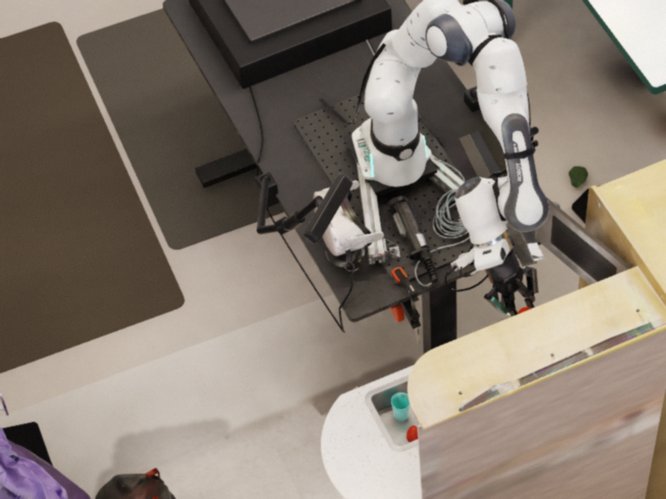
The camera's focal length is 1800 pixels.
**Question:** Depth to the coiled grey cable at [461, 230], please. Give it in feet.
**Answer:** 14.5 feet

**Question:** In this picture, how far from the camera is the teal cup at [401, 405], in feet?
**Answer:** 14.5 feet

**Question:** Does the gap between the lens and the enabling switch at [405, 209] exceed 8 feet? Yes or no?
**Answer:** Yes

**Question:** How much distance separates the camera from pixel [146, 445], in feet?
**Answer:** 16.3 feet

